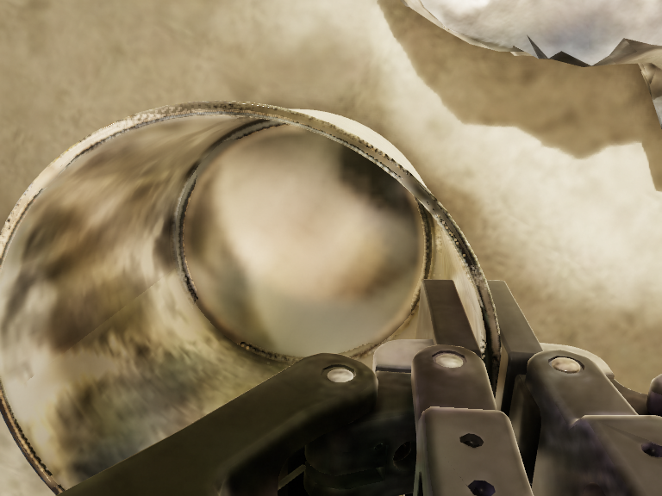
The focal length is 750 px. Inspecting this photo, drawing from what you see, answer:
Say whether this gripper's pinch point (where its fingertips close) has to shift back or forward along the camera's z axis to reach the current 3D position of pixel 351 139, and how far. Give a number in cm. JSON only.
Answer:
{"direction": "back", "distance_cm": 4.0}

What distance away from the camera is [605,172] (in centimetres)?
21.3

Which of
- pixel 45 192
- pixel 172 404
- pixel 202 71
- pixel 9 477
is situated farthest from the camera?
pixel 9 477

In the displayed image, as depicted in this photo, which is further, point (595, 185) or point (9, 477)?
point (9, 477)

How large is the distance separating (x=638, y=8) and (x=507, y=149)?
2.51 inches

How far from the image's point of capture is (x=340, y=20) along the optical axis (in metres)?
0.210

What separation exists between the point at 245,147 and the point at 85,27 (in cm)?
6.0

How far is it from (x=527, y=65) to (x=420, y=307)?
0.083 metres

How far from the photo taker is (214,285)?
22.9 cm

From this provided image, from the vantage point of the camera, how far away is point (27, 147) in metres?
0.236

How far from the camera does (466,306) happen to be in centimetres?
16.1

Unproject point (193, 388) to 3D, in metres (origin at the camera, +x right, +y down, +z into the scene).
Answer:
(-0.038, 0.039, 0.208)

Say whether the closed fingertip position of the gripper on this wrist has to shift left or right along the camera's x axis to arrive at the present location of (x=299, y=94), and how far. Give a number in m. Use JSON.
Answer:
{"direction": "left", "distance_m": 0.038}

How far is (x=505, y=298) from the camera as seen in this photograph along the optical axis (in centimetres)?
15.5

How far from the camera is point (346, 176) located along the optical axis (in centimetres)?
21.4

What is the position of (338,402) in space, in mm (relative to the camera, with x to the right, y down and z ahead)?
(1, 23, 110)

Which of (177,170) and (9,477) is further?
(9,477)

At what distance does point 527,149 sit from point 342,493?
129mm

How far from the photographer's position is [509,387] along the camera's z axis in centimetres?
13.3

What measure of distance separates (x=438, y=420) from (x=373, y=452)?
0.024 metres

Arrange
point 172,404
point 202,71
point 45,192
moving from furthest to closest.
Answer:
point 202,71 → point 172,404 → point 45,192

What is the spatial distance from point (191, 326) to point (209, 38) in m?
0.085

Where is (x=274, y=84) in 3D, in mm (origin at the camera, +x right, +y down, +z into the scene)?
(-16, -48, 218)

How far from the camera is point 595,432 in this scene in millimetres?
97

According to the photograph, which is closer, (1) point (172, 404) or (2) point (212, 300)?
(1) point (172, 404)

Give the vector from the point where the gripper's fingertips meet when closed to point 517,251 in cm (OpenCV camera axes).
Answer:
(2.7, -1.5, 5.4)

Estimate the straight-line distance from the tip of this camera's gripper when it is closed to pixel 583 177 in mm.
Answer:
72
